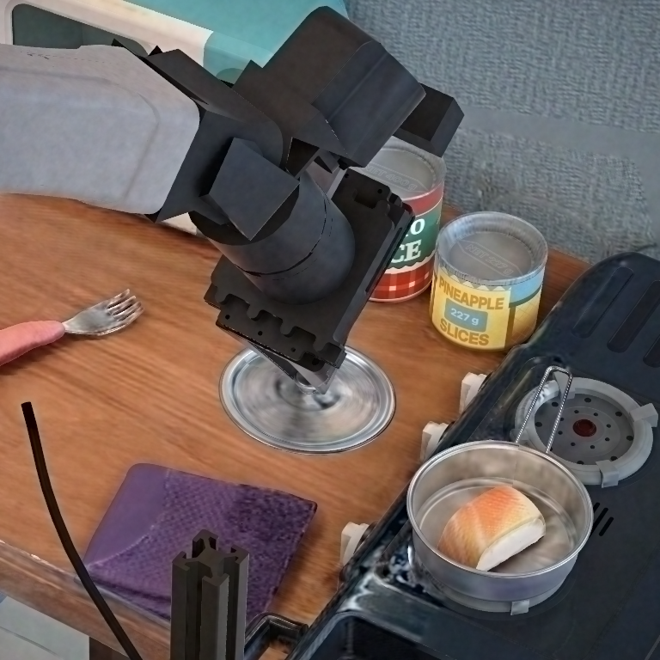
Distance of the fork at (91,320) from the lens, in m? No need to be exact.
1.5
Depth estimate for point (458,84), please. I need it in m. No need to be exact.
1.6
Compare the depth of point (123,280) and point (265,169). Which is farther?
point (123,280)
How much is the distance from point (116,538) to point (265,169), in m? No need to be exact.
0.3
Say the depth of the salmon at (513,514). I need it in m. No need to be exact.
1.3
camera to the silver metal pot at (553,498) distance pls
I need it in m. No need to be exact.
1.4
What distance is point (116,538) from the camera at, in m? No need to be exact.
1.4
